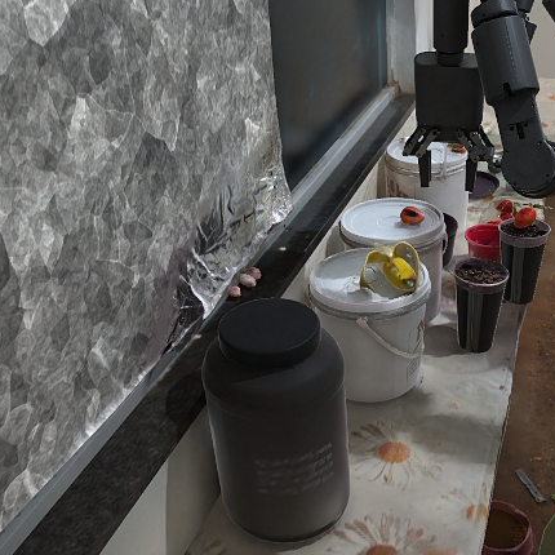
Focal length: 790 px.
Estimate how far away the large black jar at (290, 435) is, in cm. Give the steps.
True span ≈ 16.2 cm
Edges: (213, 443), (347, 430)
Apparent span = √((347 − 213)² + (443 − 430)²) = 135 px
Distance = focal length × true span ÷ apparent span = 790 × 16.2 ÷ 135 = 94.8 cm
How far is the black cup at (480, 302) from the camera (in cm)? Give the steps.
True span ≈ 16.0 cm
Edges: (480, 258), (480, 353)
Apparent span = 353 − 258 = 95 px
Distance = focal length × true span ÷ apparent span = 790 × 16.0 ÷ 95 = 133.1 cm
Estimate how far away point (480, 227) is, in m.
1.59
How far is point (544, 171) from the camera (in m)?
0.95
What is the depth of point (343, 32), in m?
1.64
